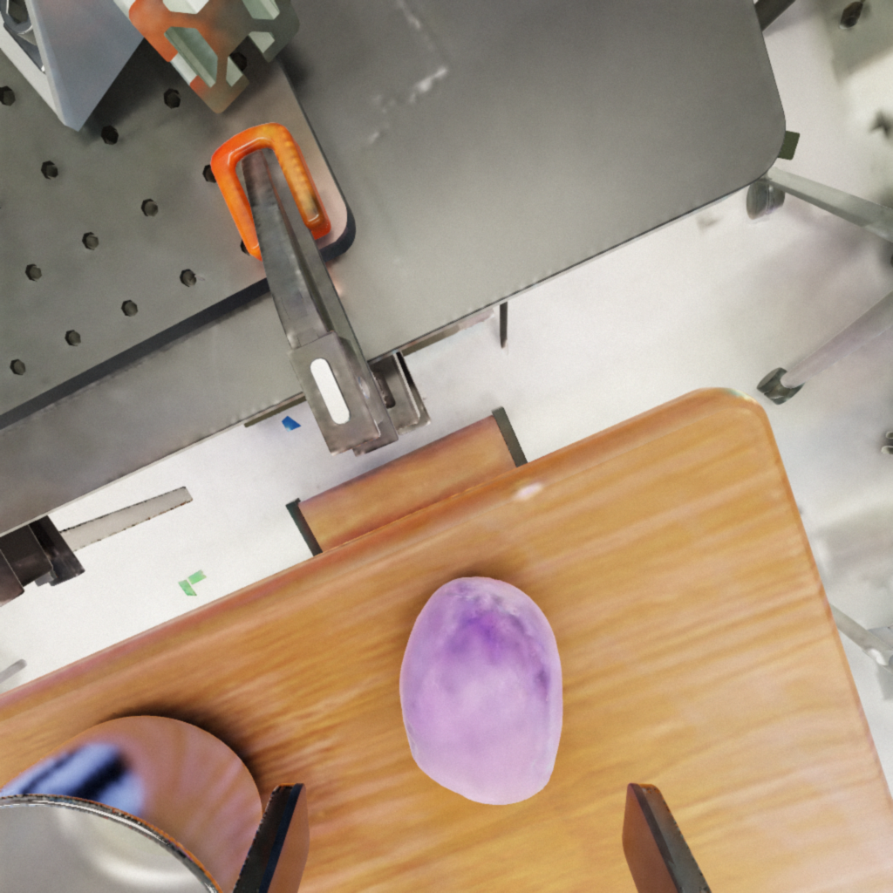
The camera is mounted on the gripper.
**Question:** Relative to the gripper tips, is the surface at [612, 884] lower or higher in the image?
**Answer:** Lower

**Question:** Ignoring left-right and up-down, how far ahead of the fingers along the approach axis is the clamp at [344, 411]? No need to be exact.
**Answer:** About 0.02m

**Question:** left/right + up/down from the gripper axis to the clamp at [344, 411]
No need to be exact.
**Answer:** Left 0.03m, up 0.10m

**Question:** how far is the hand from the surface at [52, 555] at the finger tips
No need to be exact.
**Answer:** About 0.31m

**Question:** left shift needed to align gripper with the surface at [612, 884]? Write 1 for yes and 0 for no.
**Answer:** 0

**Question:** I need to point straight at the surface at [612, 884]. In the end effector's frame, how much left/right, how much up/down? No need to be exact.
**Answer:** Right 0.07m, down 0.13m

